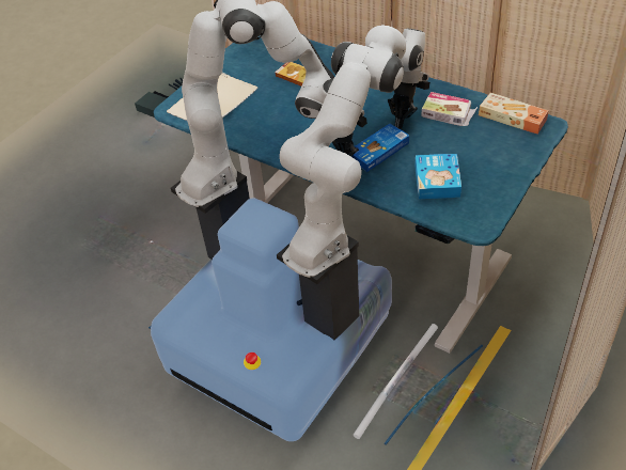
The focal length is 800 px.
The depth of the light blue cookie box @ (433, 171) is 270 cm.
Subtracting the depth of the spot at (298, 48) from that of the spot at (227, 85) gives 74 cm.
The spot at (424, 159) lies at a distance from the dark blue cookie box @ (376, 154) of about 17 cm.
The camera is separated from the spot at (424, 159) by 274 cm.
The range from the camera to the spot at (470, 116) is 295 cm.
